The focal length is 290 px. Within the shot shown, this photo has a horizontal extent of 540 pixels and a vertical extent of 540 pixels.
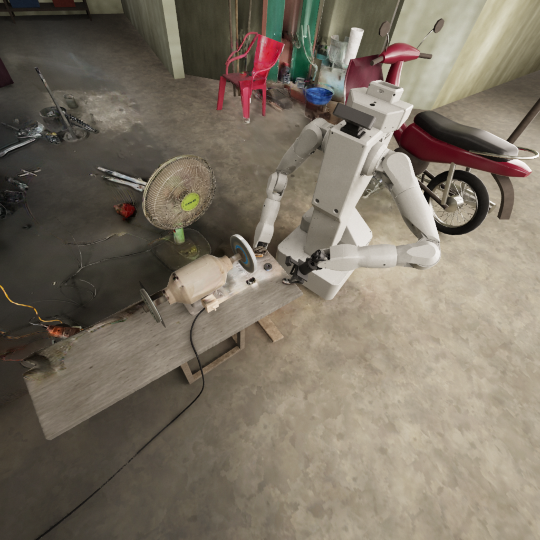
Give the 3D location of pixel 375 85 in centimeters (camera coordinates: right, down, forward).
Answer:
(46.0, -80.6, 124.8)

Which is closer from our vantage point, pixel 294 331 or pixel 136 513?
pixel 136 513

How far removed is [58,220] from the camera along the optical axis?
222.7cm

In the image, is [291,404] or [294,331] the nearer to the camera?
[291,404]

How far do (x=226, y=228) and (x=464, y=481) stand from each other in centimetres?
217.3

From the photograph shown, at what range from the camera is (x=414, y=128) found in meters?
2.371

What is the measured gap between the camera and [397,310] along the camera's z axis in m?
2.038

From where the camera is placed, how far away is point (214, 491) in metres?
1.345

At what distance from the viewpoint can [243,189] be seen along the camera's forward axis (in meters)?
2.705

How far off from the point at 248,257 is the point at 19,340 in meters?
1.494

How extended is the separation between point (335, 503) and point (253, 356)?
2.670ft

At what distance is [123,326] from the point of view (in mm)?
1309

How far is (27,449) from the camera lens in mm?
1379

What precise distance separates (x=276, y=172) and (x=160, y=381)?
1.411 meters

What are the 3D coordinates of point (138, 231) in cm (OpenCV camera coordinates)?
(-104.3, -30.4, 227.1)

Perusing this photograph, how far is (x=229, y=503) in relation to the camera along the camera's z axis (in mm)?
1322

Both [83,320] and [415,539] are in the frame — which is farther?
[83,320]
